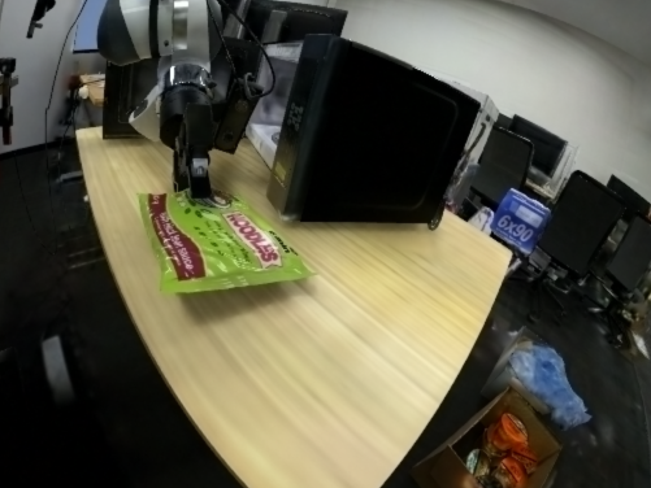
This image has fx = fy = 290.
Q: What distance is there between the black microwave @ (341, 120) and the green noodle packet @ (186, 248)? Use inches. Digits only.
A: 9.1
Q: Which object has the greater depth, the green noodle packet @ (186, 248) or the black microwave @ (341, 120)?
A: black microwave
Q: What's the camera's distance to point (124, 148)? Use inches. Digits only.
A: 19.4
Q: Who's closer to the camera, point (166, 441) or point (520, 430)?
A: point (166, 441)
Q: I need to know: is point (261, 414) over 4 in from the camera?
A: Yes
